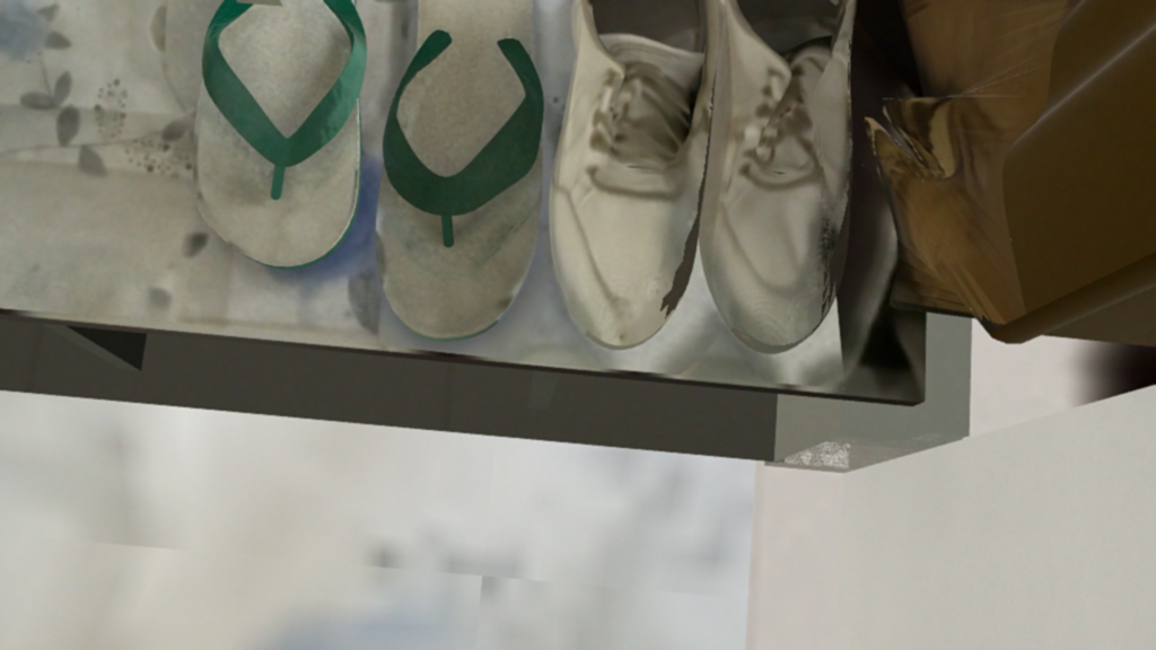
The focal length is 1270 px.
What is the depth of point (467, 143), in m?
0.856
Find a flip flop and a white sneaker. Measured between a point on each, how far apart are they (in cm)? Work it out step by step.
Flip flop: at (430, 234), depth ≈ 84.2 cm
White sneaker: at (633, 174), depth ≈ 80.3 cm
Difference across the image ≈ 13.7 cm
Depth difference = 84.2 − 80.3 = 3.9 cm
Distance = √(difference across the image² + depth difference²) = √(13.7² + 3.9²) = 14.2 cm
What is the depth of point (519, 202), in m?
0.851
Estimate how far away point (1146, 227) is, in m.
0.519
